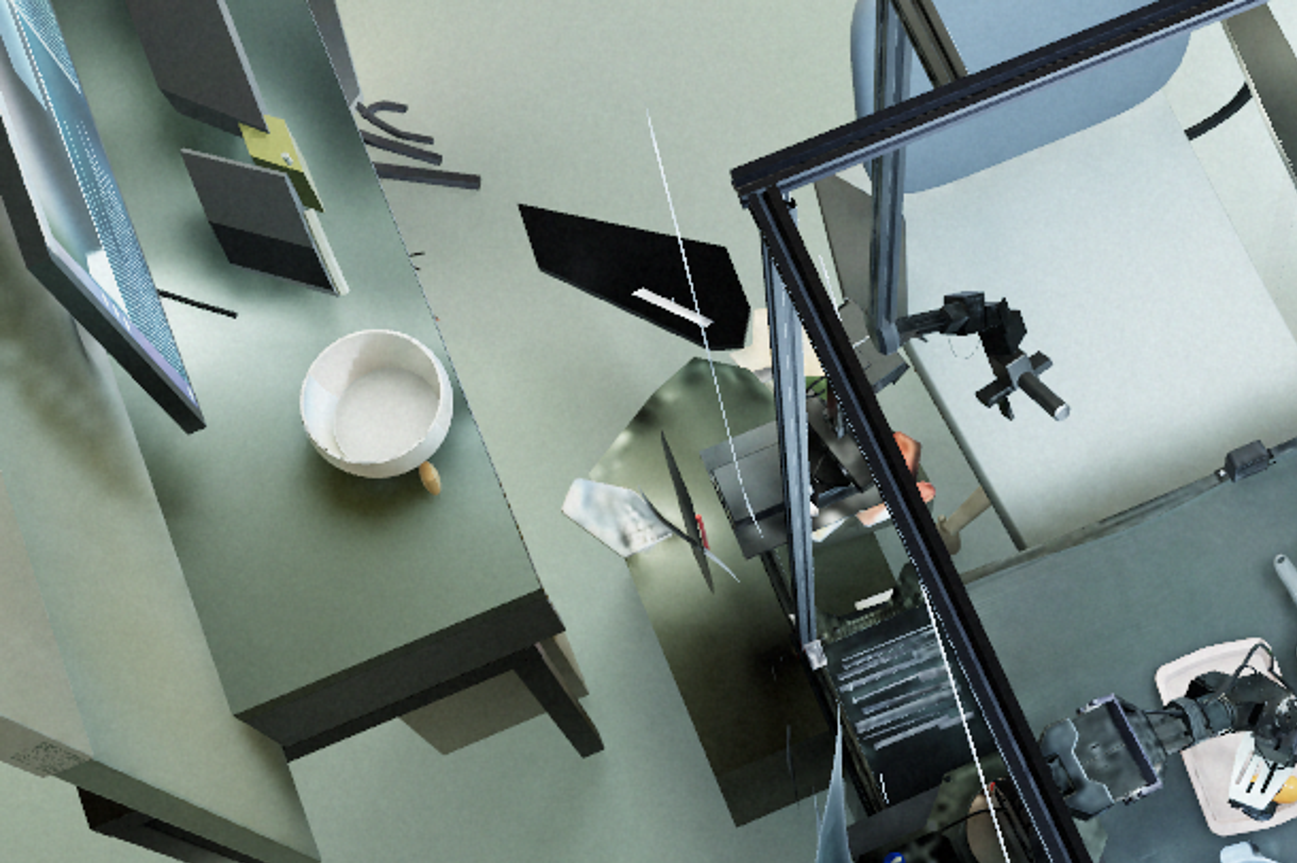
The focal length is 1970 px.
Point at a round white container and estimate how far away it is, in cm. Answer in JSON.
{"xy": [358, 392], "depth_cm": 230.2}
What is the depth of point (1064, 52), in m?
1.221
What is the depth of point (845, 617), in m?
2.441
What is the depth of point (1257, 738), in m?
2.190
